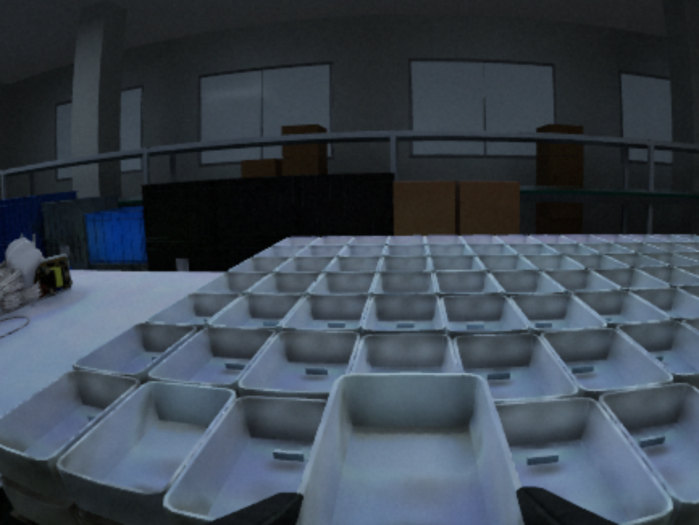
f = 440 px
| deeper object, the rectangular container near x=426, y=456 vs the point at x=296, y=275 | The point at x=296, y=275 |
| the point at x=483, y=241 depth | 0.473 m |
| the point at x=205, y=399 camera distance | 0.146 m |
